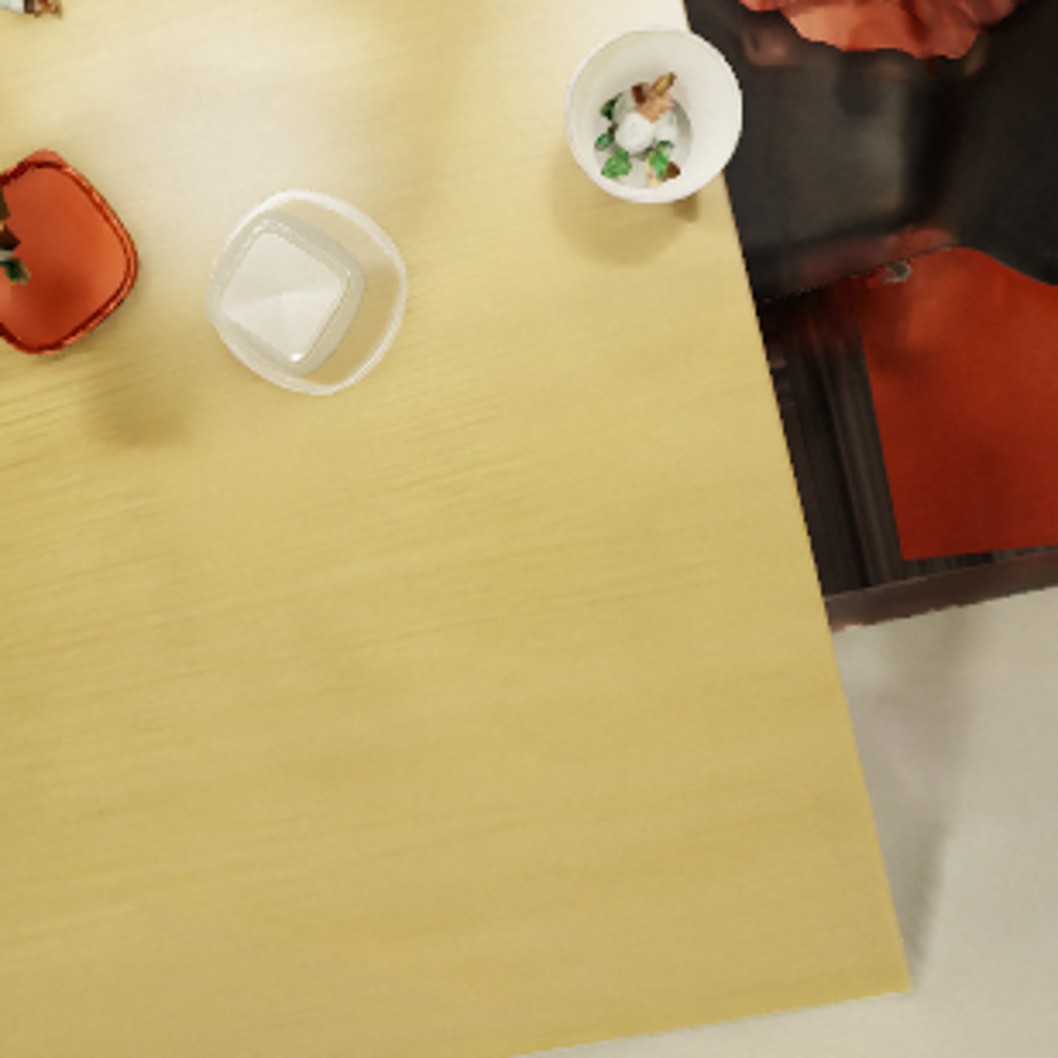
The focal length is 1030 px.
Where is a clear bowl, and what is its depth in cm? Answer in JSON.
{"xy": [317, 286], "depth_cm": 59.1}
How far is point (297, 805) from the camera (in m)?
0.71
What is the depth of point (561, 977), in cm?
70.3
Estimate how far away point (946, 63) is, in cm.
84.5
